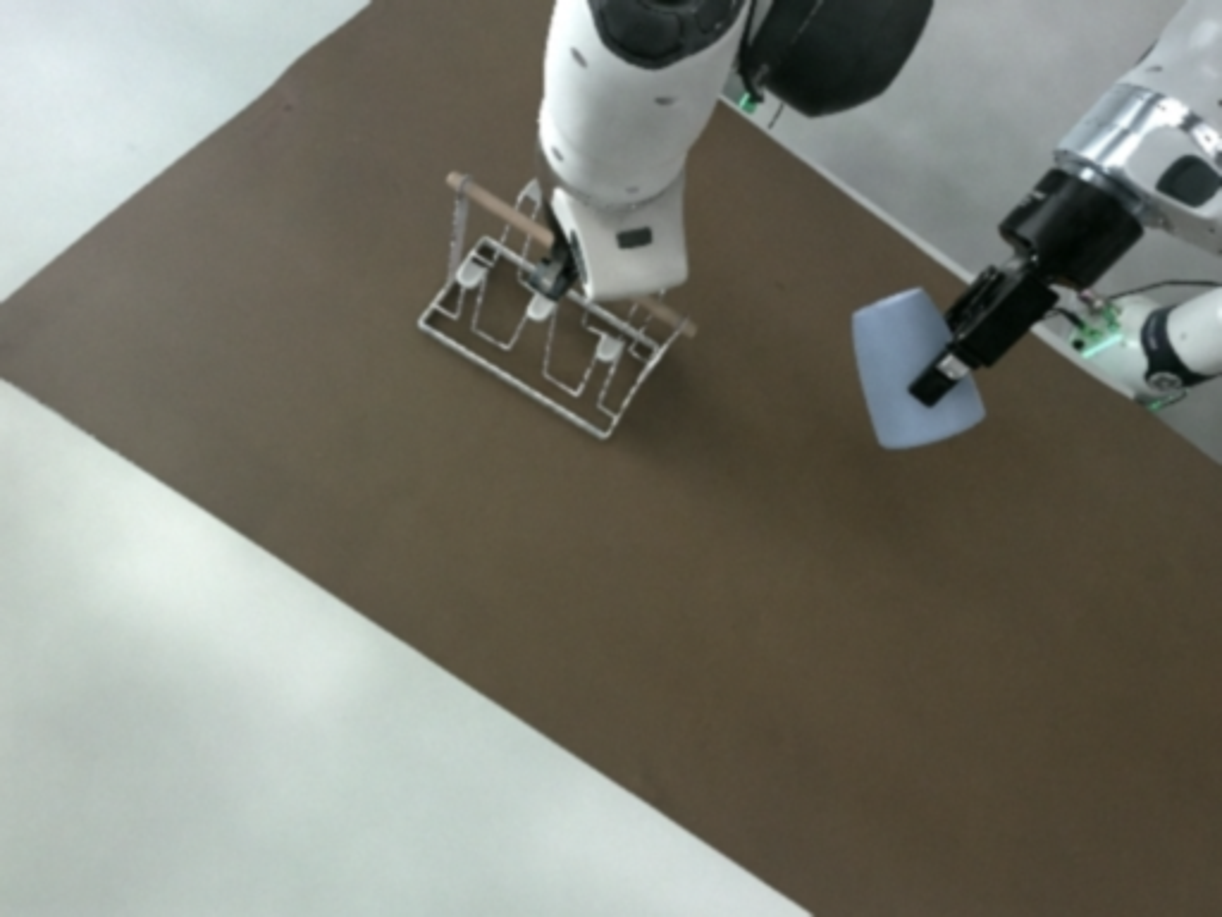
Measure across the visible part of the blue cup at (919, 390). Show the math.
Actual size ≈ 11.0 cm
Edges: (889, 298), (936, 441)
Size in the image = sqrt((936 - 889)^2 + (441 - 298)^2) = 151 px
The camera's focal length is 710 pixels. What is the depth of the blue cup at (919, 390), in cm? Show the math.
Depth = focal length * actual size / size in the image = 710 * 11.0 / 151 = 51.7 cm
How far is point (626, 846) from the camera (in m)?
0.655
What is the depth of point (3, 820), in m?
0.540
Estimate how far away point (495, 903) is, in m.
0.613
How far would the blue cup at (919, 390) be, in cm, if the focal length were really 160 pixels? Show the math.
Depth = focal length * actual size / size in the image = 160 * 11.0 / 151 = 11.7 cm
